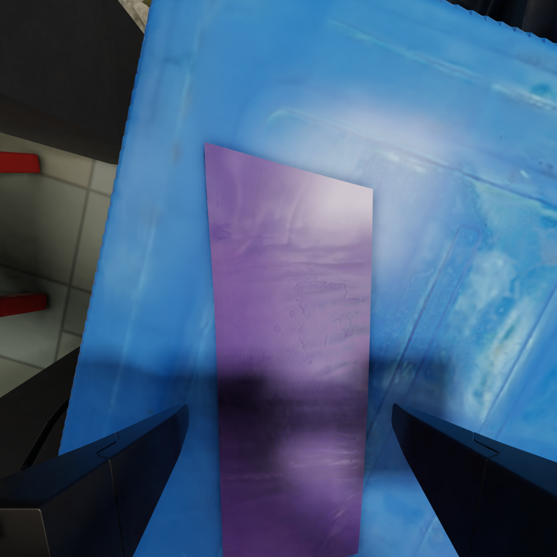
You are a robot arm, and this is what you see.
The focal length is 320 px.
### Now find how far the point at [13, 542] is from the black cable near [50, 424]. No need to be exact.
Approx. 23 cm

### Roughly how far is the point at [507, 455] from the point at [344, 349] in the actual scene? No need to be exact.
Approx. 7 cm

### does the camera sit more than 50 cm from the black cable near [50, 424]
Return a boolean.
False

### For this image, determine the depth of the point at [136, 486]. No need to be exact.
Approx. 9 cm

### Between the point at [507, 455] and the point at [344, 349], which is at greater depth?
The point at [344, 349]

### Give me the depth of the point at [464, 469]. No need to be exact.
Approx. 9 cm

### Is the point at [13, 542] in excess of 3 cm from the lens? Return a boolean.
True

